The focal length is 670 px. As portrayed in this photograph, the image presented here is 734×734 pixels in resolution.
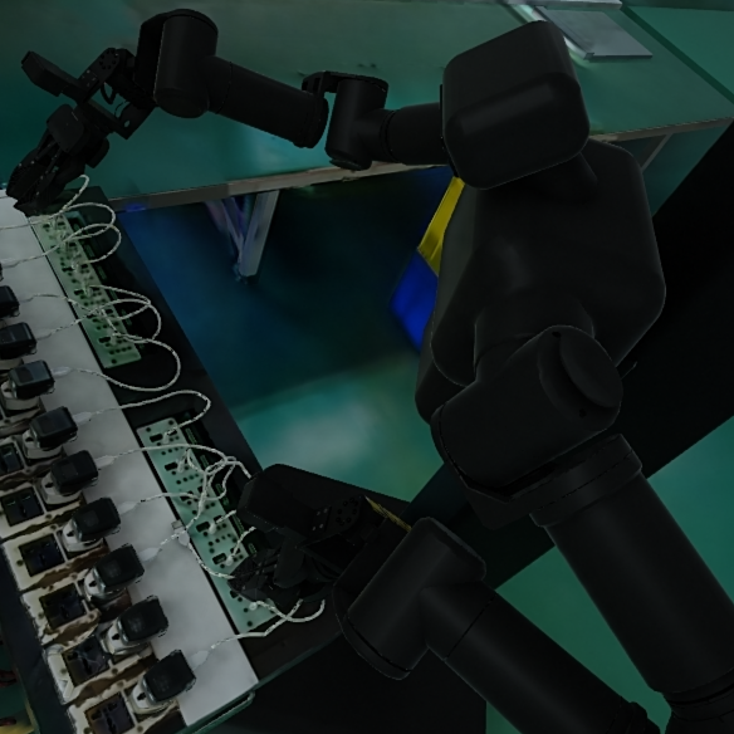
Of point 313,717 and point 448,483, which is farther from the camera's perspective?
point 313,717

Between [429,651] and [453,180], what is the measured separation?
4.215ft

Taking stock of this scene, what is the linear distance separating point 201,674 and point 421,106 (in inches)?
31.28

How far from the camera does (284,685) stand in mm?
1299

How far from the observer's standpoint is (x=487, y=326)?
56.3 centimetres

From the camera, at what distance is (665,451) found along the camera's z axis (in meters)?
0.795

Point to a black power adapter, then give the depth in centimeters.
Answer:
(167,670), 73.2 centimeters

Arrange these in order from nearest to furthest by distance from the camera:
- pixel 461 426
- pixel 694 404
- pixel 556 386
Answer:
pixel 556 386, pixel 461 426, pixel 694 404

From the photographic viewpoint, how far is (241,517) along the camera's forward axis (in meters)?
0.656

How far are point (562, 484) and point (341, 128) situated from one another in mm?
690

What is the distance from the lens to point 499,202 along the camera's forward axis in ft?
1.987

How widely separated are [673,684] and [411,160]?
28.81 inches

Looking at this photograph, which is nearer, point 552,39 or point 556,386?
point 556,386

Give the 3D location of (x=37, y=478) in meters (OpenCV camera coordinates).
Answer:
(-0.429, 0.145, 0.855)

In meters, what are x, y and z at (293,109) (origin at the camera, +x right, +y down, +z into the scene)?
(-0.108, -0.375, 0.972)

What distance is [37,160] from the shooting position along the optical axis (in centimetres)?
97.6

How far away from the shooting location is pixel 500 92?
20.93 inches

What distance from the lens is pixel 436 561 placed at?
561mm
